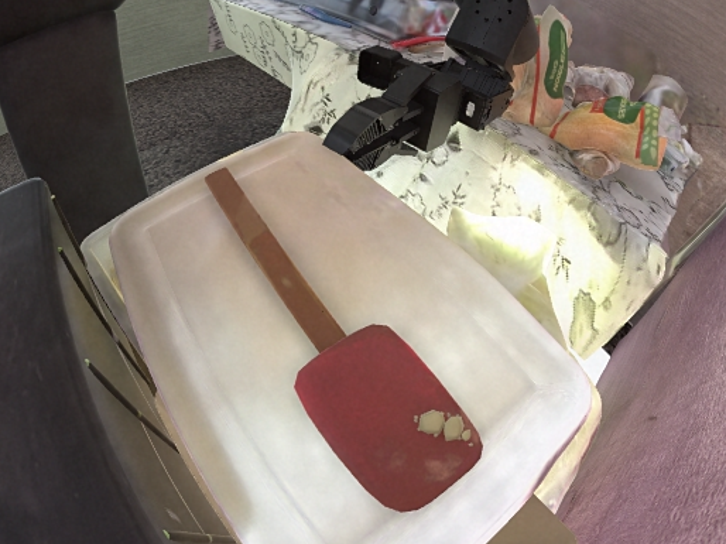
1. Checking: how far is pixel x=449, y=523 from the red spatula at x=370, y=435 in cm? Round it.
6
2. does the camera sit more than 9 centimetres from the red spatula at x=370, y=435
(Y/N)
Y.
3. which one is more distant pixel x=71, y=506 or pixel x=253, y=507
pixel x=253, y=507
